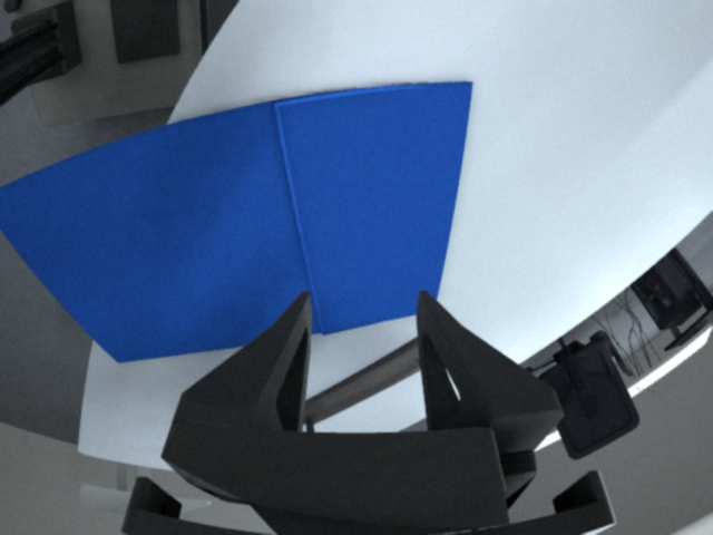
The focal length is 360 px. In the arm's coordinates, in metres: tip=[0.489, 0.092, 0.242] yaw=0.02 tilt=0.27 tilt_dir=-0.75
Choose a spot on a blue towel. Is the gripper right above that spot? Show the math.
Blue towel: at (360, 191)
Going straight down, the gripper lands at: (319, 128)
Error right in the image ~ 0.032 m
Error up in the image ~ -0.063 m
Image right, in the arm's axes = (cos(yaw), sin(yaw)) = (cos(0.02), sin(0.02)) = (1.000, 0.020)
Image up, in the arm's axes = (-sin(yaw), cos(yaw)) = (-0.020, 1.000)
Move = error right * image right + error up * image up = 0.032 * (1.000, 0.020) + (-0.063) * (-0.020, 1.000) = (0.033, -0.062) m
Target = tip + move = (0.489, 0.092) + (0.033, -0.062) = (0.522, 0.030) m
Distance to move = sqrt(0.033**2 + (-0.062)**2) = 0.070 m
Lined up (within 0.02 m)? 0.070 >= 0.02, so no
